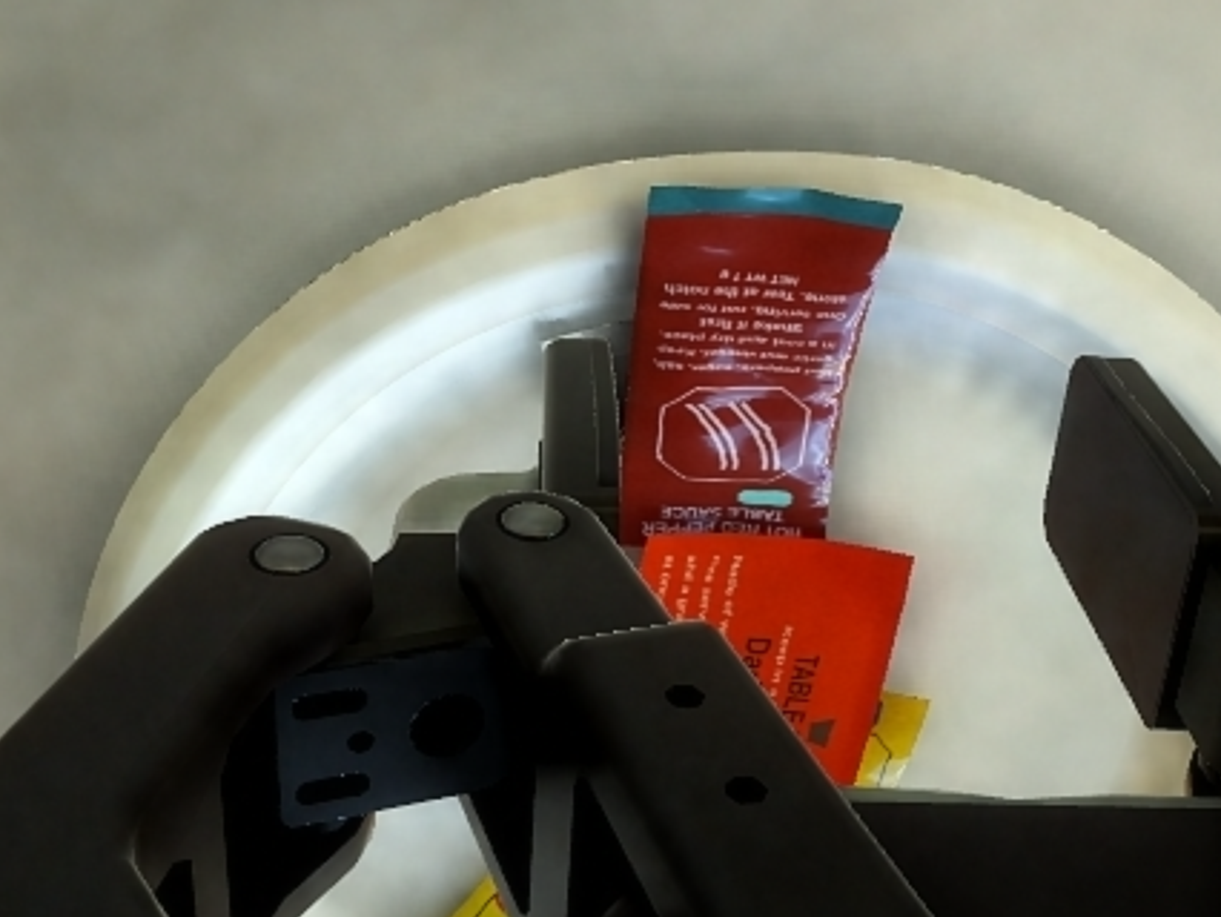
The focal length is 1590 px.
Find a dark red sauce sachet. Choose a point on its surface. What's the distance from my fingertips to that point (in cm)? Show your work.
Where the fingertips would meet: at (828, 417), depth ~ 17.2 cm
Dark red sauce sachet: at (723, 273), depth ~ 23.0 cm
Forward = object depth - fingertip depth = 23.0 - 17.2 = 5.8 cm
Right of the fingertips ~ -0.6 cm
Down from the fingertips ~ -1.9 cm
Straight-line distance = sqrt(forward**2 + right**2 + down**2) = sqrt(5.8**2 + (-0.6)**2 + (-1.9)**2) = 6.1 cm
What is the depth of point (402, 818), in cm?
30.5
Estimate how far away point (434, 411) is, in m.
0.266
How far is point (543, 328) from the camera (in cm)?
25.2
